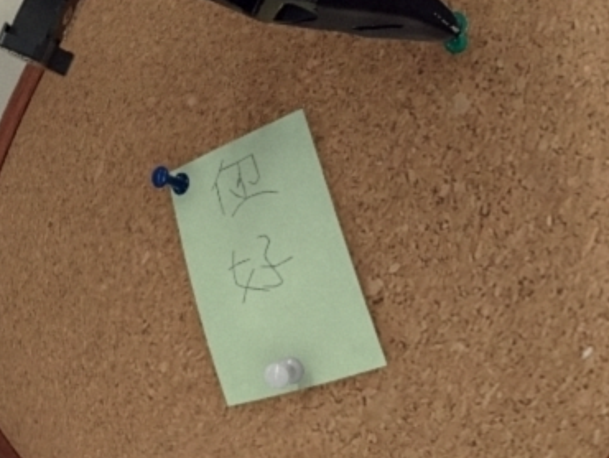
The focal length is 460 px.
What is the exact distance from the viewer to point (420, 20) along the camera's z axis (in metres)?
0.078

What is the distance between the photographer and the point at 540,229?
0.346ft

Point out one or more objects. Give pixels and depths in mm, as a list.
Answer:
- green note (251,295): 132 mm

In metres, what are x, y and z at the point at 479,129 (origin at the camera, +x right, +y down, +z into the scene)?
(0.046, -0.026, 0.114)

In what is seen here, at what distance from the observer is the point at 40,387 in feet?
0.555

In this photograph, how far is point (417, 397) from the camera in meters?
0.114

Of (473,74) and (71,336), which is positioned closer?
(473,74)

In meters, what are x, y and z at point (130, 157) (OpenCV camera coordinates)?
(-0.064, -0.024, 0.158)

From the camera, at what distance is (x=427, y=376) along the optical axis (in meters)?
0.113

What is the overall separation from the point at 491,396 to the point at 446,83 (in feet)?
0.282

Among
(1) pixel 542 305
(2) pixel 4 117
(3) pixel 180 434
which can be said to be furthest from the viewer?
(2) pixel 4 117

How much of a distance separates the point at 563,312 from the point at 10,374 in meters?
0.222

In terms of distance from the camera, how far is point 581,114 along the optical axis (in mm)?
103

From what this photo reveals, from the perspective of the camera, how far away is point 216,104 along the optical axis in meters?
0.146

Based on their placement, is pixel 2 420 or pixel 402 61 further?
pixel 2 420

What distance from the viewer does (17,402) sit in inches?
6.93

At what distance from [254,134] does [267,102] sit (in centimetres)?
1.1

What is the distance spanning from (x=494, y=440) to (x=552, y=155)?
0.254 feet
